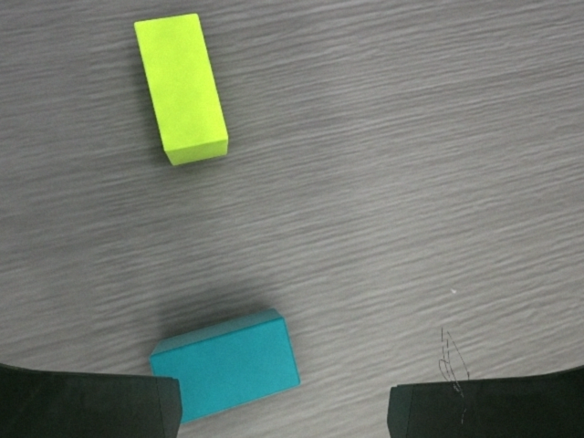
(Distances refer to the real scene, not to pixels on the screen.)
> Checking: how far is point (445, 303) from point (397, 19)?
5.5 inches
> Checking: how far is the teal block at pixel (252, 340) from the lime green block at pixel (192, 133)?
3.1 inches
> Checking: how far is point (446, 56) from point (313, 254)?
4.7 inches
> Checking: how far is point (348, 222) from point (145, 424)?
5.0 inches
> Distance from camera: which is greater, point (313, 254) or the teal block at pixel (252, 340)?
point (313, 254)
